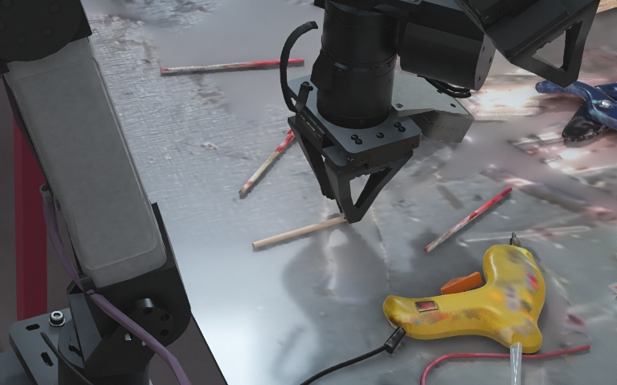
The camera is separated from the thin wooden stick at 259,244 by 1.7 m.
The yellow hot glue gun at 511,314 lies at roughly 1.7 m from the camera.
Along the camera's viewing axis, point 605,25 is 2.0 m out.
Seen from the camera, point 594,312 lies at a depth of 1.7 m.
